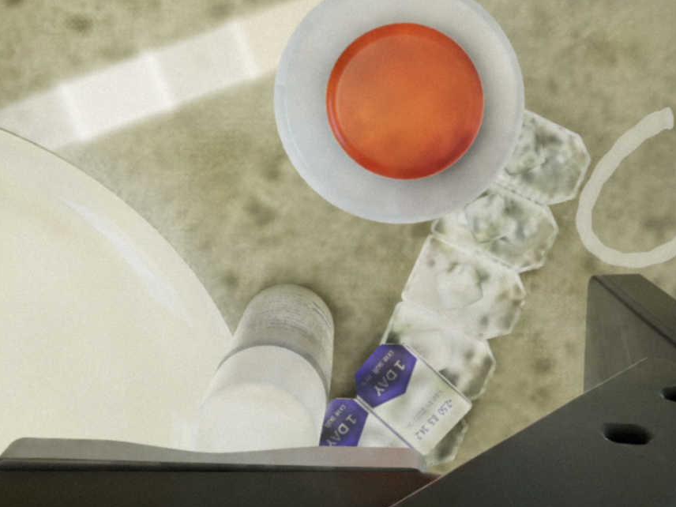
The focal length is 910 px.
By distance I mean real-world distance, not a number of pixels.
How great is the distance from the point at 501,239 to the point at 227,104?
0.386 feet

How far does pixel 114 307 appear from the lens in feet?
1.658

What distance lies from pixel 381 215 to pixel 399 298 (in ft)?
0.460

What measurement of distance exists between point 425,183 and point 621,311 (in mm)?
111

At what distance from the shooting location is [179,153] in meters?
0.352

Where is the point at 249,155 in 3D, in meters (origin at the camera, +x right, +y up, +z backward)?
(-0.034, 0.038, -0.352)

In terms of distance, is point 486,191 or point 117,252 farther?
point 117,252

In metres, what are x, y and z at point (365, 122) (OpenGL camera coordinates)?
(0.006, 0.029, -0.198)

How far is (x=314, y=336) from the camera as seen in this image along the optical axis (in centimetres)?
30.4

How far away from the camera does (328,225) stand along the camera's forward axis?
0.356 meters

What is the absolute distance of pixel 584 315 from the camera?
0.361m

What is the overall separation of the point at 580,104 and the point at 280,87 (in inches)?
6.53

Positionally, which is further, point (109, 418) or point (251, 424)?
point (109, 418)

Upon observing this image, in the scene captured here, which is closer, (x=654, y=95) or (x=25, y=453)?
(x=25, y=453)

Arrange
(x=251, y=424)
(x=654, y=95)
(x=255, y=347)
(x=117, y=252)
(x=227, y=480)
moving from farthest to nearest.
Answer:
(x=117, y=252)
(x=654, y=95)
(x=255, y=347)
(x=251, y=424)
(x=227, y=480)

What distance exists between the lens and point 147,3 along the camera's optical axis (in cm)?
34.2

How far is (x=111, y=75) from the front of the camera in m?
0.347

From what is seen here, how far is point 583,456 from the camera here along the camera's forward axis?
0.050 meters

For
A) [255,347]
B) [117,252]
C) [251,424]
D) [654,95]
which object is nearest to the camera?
[251,424]

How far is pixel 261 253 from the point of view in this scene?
0.358m

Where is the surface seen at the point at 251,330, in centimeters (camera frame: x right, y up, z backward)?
(-2.8, -2.5, -29.6)

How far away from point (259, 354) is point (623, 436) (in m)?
0.216
